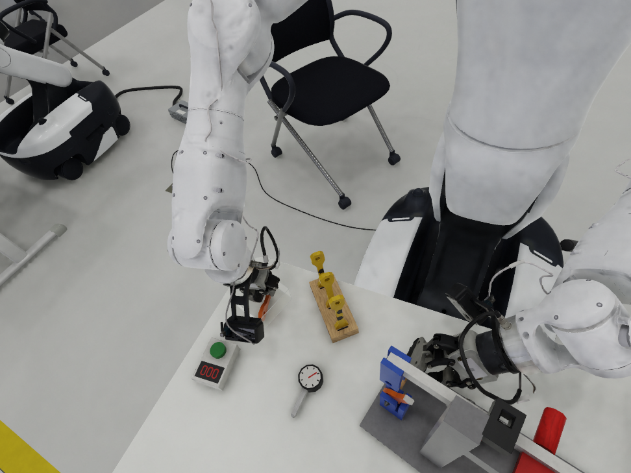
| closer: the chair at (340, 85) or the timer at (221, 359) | The timer. |
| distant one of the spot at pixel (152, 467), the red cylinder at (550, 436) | The spot at pixel (152, 467). |
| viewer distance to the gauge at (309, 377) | 0.652m. |
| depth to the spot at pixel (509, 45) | 0.490m. |
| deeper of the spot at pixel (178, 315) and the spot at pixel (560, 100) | The spot at pixel (178, 315). |
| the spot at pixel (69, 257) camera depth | 1.860m. |
